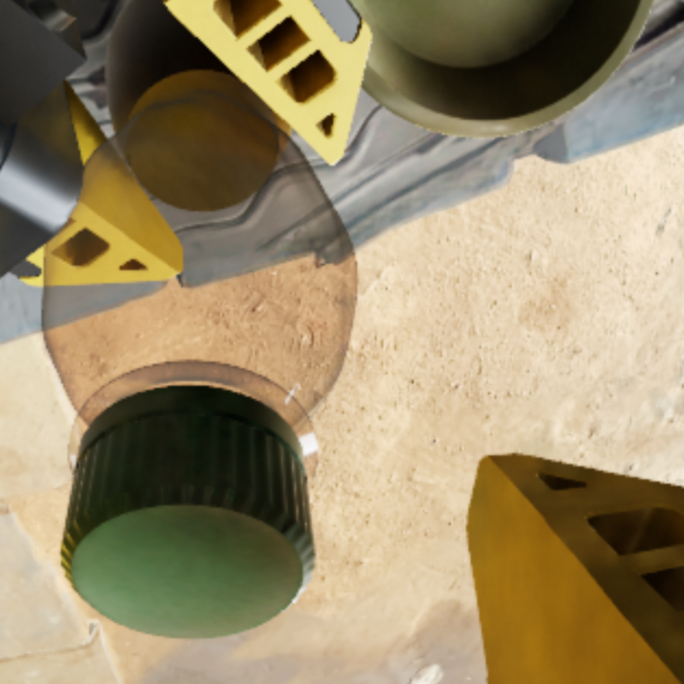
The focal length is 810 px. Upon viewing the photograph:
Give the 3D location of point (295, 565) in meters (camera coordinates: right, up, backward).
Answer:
(-0.005, -0.024, -0.087)

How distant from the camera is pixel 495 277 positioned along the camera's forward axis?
5.718ft

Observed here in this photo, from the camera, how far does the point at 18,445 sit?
1.528m

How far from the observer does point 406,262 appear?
1656mm

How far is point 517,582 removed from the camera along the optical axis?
8.8 cm

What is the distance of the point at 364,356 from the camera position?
177.4cm

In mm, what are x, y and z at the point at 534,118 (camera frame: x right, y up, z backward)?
(71, 78, -281)

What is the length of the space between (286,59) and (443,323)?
1.646 m

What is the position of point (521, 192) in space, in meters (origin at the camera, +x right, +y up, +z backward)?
(0.376, 0.297, -1.634)

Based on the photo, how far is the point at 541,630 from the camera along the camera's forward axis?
0.262 feet

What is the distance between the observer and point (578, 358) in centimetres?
194.5

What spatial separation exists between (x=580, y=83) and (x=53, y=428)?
1.430 meters

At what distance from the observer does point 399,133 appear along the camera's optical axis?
297 mm

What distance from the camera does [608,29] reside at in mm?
275
